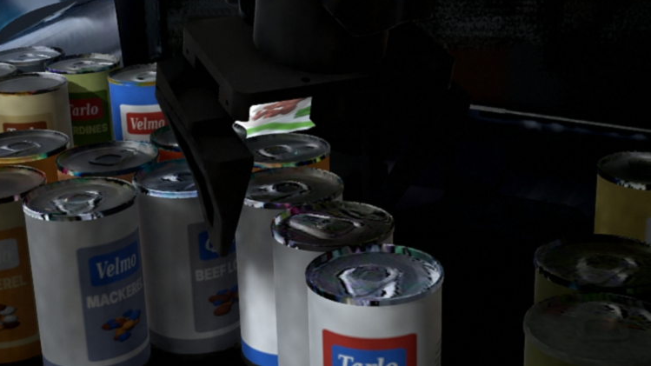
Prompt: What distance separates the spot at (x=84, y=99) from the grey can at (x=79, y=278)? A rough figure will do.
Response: 29 centimeters

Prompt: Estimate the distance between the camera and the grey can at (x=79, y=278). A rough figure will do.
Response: 50 centimeters

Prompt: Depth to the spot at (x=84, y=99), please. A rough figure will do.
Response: 76 centimeters

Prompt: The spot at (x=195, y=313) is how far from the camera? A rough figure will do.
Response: 53 centimeters

